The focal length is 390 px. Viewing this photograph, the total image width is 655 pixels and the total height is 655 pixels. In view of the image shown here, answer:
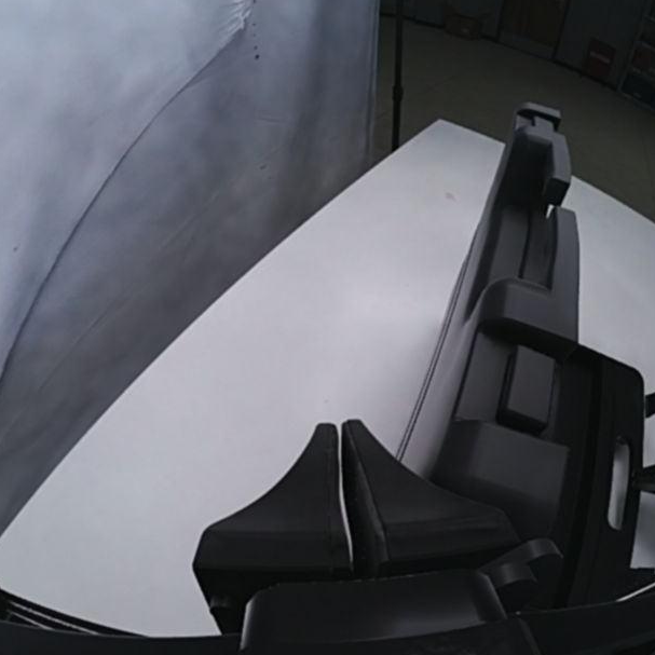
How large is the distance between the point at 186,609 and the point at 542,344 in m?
0.314

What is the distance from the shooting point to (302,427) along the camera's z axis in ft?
1.090

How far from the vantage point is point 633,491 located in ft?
0.832

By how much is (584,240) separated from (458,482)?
58.3 cm

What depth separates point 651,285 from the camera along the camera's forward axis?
44.3cm

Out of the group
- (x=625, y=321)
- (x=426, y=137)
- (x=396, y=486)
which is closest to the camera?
(x=396, y=486)

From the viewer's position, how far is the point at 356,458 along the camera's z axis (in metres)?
0.088

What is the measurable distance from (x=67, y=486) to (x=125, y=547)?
88 mm

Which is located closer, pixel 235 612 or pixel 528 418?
pixel 235 612

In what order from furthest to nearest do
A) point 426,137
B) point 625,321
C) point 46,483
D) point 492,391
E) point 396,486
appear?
point 426,137
point 625,321
point 46,483
point 492,391
point 396,486

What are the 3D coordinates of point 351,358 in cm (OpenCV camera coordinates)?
(2.3, 3.0, 37.3)

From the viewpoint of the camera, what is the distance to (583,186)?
1.932 ft

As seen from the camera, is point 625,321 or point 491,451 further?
point 625,321

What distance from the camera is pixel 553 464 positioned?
0.070 metres

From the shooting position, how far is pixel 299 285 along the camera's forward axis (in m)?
0.428

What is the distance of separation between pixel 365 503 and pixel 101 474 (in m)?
0.335

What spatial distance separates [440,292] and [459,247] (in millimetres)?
88

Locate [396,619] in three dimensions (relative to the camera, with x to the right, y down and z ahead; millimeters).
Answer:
(5, 21, 22)

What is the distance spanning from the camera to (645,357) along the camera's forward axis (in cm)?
37.0

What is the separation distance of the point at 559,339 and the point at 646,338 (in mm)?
465

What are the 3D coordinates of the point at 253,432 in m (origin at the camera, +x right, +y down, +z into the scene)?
(-0.066, 0.093, 0.329)

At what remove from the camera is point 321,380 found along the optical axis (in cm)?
36.0
